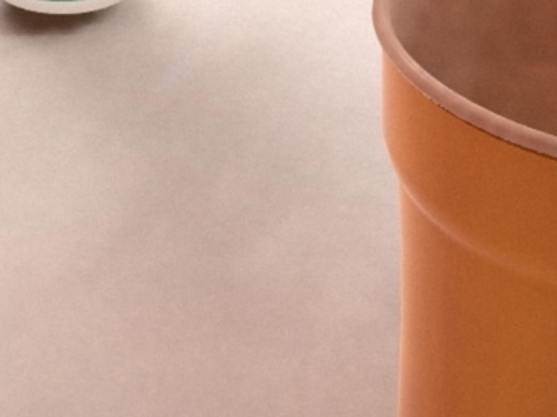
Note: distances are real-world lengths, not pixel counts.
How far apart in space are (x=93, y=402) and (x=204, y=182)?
9.3 centimetres

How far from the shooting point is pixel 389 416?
0.299 meters

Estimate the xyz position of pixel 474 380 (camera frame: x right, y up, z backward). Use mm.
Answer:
(34, -29, -222)

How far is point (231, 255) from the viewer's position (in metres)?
0.345

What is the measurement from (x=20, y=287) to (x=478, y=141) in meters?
0.173

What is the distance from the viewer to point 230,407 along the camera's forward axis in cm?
29.8

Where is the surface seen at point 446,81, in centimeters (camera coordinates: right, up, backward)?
(3.2, 2.4, -24.6)

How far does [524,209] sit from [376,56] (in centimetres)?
25.5

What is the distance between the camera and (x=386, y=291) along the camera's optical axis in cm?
33.6

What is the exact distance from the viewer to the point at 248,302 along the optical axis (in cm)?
32.9

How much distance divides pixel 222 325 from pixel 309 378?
2.8cm

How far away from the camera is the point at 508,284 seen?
7.99 inches

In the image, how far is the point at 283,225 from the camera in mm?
357

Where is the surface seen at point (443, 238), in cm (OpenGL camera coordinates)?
(2.7, -0.5, -21.0)

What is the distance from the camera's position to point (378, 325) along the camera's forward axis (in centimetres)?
32.4

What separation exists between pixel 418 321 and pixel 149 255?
0.416 feet

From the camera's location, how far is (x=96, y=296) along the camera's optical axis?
32.8cm
